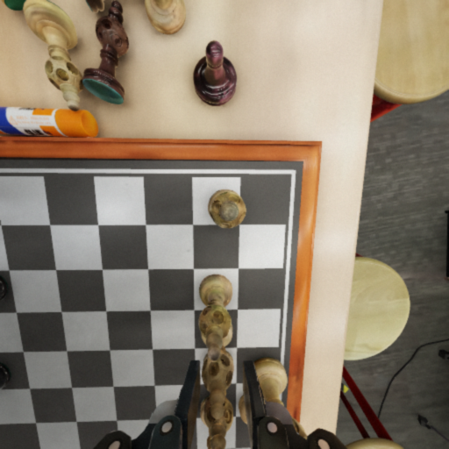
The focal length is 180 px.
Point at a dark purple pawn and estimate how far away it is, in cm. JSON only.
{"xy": [221, 74], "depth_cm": 13.8}
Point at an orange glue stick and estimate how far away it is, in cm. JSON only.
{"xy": [21, 120], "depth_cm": 13.7}
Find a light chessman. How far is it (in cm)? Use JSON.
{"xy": [56, 21], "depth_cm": 12.7}
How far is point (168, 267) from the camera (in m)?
0.157
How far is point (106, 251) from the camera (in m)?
0.153
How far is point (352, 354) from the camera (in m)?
0.557
